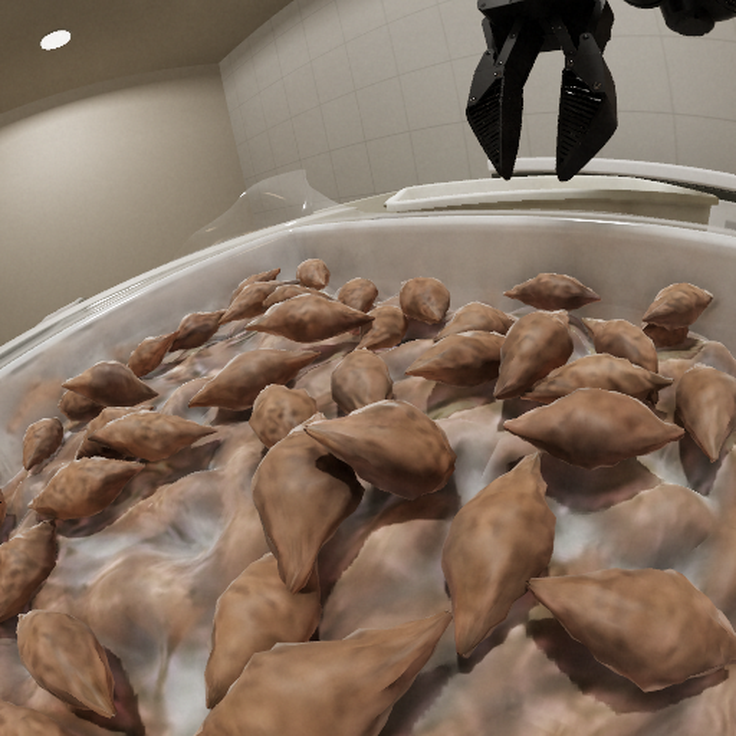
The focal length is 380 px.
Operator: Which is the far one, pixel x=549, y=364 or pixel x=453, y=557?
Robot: pixel x=549, y=364
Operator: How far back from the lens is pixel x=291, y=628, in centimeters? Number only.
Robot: 6.2
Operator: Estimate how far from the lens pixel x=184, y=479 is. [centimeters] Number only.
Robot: 11.9
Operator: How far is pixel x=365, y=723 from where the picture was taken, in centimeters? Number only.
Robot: 3.6
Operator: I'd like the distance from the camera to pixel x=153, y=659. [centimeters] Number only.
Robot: 7.0
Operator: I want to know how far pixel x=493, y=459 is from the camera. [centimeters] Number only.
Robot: 11.1
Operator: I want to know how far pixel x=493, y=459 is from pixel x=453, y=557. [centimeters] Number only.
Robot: 5.1
